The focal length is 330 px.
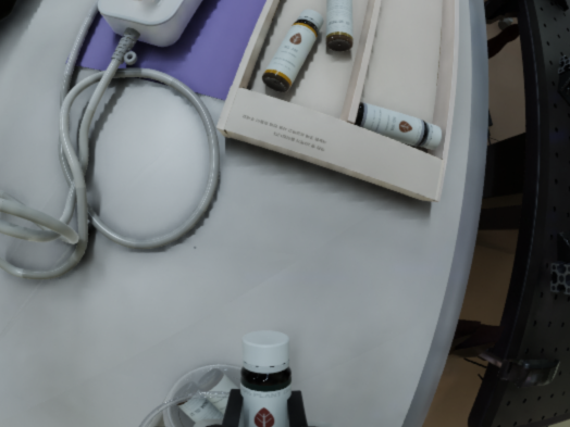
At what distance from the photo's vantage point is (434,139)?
25.8cm

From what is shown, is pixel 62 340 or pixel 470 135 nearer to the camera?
pixel 62 340

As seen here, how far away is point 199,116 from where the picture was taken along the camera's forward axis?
257 mm

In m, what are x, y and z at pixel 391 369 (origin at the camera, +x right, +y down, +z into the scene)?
(0.097, 0.142, 0.271)

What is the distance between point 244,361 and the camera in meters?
0.14

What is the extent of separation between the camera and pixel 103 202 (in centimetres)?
24.2

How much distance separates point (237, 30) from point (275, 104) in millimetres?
94

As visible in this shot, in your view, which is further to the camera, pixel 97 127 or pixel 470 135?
pixel 470 135

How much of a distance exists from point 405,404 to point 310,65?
0.32 m

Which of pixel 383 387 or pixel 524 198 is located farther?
pixel 524 198

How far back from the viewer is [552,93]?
282 mm

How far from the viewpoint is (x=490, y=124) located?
110.0 cm

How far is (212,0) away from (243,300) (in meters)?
0.27

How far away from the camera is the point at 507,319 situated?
29.2 cm

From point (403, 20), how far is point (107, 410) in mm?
466

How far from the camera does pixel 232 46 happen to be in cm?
26.2

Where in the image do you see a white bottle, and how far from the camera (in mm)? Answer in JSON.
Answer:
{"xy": [302, 40], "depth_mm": 243}

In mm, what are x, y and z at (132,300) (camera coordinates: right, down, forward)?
(-121, 70, 242)
